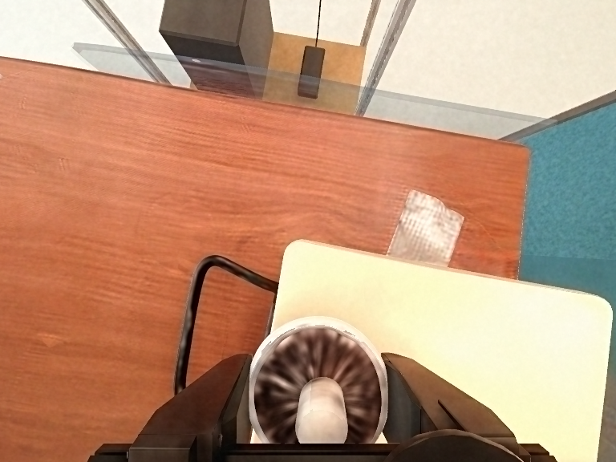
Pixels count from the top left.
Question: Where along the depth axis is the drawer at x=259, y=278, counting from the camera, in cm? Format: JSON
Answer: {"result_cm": 19.0}

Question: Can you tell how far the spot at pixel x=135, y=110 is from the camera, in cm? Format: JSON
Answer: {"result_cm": 24.0}

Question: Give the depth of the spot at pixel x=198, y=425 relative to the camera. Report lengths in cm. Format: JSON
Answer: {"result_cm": 6.2}

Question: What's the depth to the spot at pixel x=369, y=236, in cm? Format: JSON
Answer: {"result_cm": 23.7}

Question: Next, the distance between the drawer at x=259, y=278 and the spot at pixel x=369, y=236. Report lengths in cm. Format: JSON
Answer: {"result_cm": 9.6}

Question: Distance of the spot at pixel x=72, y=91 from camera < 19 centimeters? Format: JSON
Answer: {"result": false}

